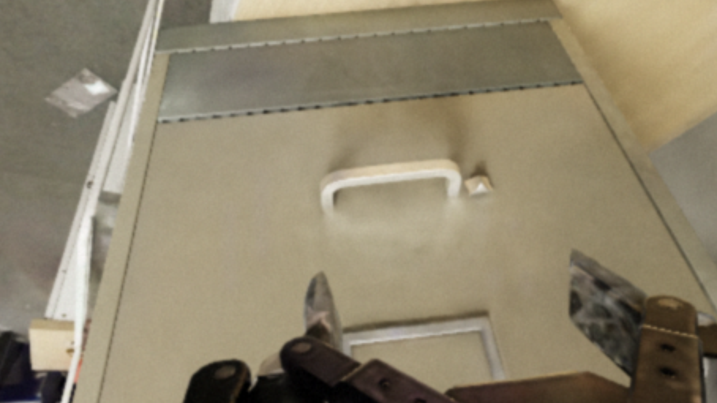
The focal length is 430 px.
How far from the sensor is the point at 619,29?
0.465 meters

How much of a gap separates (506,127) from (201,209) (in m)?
0.233

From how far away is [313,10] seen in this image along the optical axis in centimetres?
41.0

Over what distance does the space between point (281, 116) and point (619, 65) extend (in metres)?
0.421

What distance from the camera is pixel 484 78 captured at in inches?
14.08

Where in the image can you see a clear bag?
(89, 87)

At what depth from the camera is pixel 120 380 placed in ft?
0.766

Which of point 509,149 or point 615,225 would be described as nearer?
point 615,225

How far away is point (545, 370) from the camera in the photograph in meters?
0.231

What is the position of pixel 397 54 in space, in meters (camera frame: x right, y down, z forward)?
(0.034, -0.130, 0.378)

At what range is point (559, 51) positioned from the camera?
375 millimetres

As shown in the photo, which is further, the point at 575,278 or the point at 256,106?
the point at 256,106

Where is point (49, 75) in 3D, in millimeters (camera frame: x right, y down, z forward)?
(-1062, -435, 1466)

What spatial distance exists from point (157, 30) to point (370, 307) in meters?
1.410

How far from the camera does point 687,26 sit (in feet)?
1.545

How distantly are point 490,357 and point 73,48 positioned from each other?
1.640 meters

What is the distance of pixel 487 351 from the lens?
23.5 centimetres

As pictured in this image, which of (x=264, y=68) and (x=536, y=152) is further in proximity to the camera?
(x=264, y=68)
